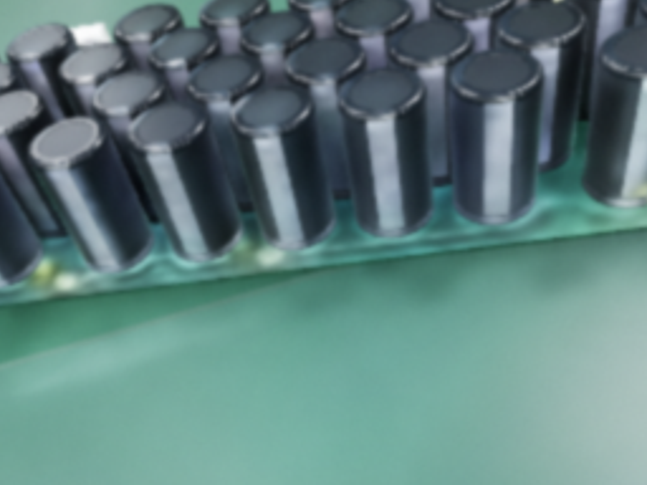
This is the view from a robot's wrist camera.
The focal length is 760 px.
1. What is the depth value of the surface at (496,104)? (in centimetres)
29.2 centimeters.
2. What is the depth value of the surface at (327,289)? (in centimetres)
32.7 centimeters.
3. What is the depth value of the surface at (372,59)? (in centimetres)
34.7 centimeters.
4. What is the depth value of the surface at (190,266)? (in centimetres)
34.7 centimeters.
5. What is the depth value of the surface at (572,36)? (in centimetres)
31.2 centimeters.
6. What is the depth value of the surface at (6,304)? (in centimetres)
34.8 centimeters.
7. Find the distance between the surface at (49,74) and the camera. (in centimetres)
38.3 centimeters.
